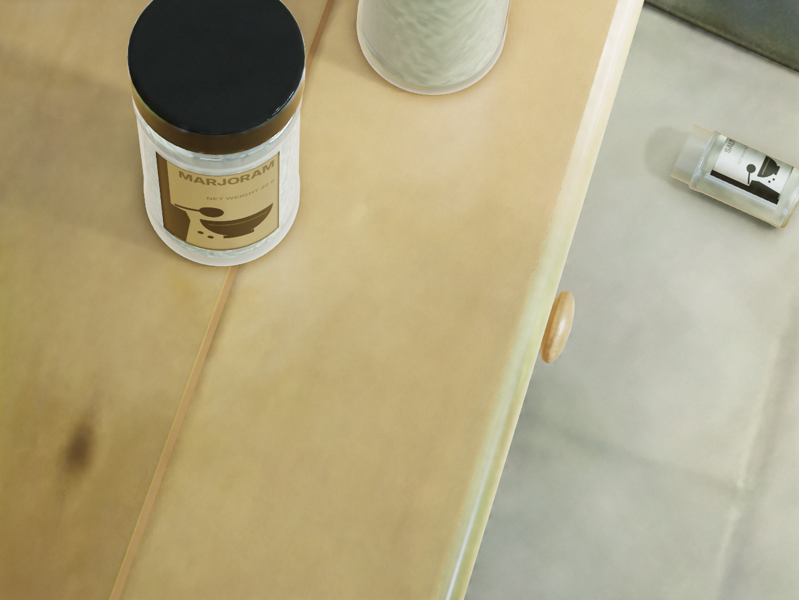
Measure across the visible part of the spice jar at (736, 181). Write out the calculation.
Real size ≈ 4.3 cm
Edge pixels: (727, 204), (752, 147)
Size in pixels = √((752 - 727)² + (204 - 147)²) = 62 px
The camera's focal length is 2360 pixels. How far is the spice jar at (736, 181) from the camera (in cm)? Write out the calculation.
Distance from the camera = focal length · real size / size in pixels = 2360 · 4.3 / 62 = 163.7 cm
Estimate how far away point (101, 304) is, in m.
0.659
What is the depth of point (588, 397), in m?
1.599
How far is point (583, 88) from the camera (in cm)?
69.1
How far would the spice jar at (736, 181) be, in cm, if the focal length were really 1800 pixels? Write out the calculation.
Distance from the camera = focal length · real size / size in pixels = 1800 · 4.3 / 62 = 124.8 cm
